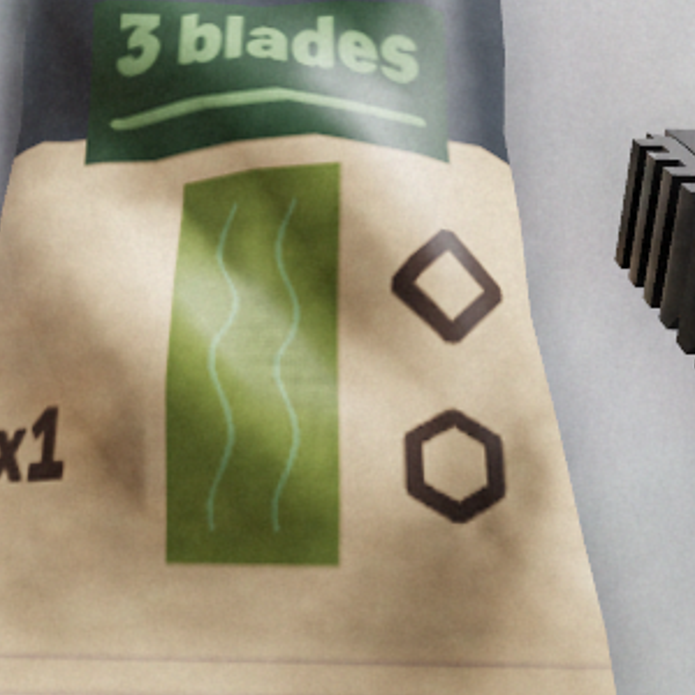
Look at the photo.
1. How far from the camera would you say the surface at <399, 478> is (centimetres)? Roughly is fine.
About 10 cm.
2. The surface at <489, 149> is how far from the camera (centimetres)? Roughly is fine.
About 11 cm.
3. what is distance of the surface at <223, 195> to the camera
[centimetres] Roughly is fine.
About 10 cm.
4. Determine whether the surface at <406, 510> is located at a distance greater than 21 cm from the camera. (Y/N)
N.
